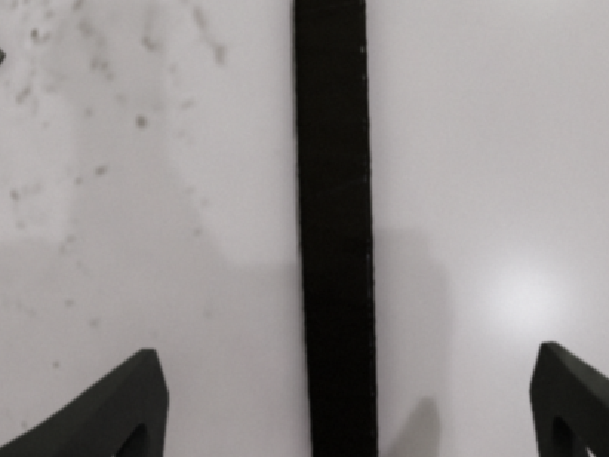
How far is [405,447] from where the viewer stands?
15.2 cm

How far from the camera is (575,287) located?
14.6 cm

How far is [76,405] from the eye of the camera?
8.3 centimetres

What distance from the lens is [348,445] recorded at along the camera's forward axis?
0.487ft

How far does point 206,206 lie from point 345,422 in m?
0.067

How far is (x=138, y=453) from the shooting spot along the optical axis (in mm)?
99

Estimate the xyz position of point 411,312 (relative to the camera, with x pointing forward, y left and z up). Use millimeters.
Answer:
(149, -28, -22)

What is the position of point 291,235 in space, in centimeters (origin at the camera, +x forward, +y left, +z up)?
(15.0, 0.3, -0.2)

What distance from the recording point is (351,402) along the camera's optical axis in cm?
14.7

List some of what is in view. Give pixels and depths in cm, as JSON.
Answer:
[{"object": "saw blade", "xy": [348, 264], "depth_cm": 14.5}]

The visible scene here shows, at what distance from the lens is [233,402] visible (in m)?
0.154

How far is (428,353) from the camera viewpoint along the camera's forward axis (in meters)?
0.149

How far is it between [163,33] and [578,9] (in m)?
0.112
